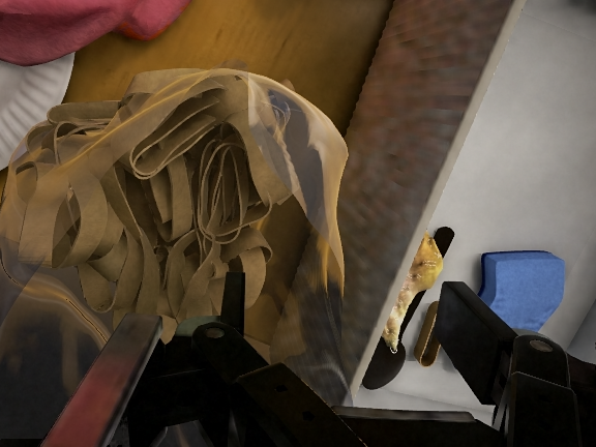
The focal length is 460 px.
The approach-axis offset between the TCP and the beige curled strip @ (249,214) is 58 mm.
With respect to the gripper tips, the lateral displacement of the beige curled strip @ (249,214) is 34 mm left.
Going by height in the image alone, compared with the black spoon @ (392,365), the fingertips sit higher.
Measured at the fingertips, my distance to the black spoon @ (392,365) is 245 mm.
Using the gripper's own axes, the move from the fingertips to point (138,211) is 89 mm left, 11 mm up and 64 mm forward.
